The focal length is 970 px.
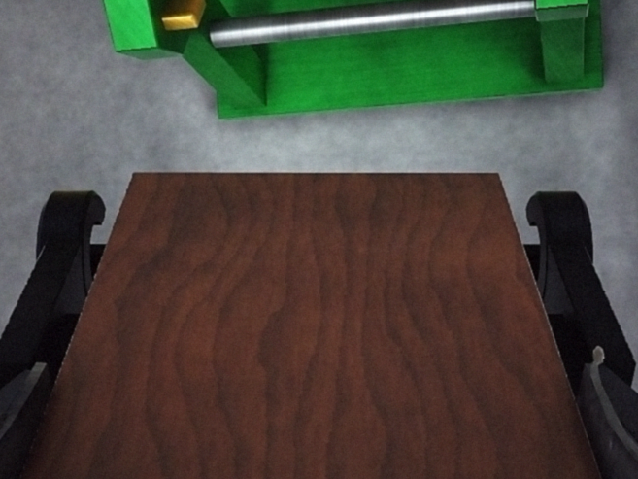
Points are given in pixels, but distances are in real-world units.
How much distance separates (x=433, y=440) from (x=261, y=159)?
234 millimetres

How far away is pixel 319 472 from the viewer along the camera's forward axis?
114 mm

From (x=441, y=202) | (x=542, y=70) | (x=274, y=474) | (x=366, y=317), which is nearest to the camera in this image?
(x=274, y=474)

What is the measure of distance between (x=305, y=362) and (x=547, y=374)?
32 millimetres

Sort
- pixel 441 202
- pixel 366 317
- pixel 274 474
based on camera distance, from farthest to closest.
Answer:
pixel 441 202 > pixel 366 317 > pixel 274 474

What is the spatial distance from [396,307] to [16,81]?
0.265m

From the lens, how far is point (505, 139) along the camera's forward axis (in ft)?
1.058

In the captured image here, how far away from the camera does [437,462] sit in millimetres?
115

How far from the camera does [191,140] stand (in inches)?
13.76

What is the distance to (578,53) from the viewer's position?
28.4cm

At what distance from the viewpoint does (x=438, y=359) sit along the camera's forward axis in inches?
5.21

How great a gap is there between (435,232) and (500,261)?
13mm

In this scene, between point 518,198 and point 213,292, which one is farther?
point 518,198

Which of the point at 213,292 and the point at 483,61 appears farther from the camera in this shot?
the point at 483,61

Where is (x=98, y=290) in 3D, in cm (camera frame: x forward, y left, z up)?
(14.7, 3.3, -0.8)

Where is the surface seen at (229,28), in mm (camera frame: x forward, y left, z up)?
(279, 26, 60)

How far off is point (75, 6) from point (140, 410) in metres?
0.267

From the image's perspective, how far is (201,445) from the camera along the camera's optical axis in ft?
0.386

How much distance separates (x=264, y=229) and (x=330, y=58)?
17.3 centimetres

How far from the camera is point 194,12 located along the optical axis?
0.805 ft

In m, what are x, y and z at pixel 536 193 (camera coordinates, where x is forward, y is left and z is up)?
(0.169, -0.038, 0.008)

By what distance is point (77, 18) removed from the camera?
35.8 centimetres
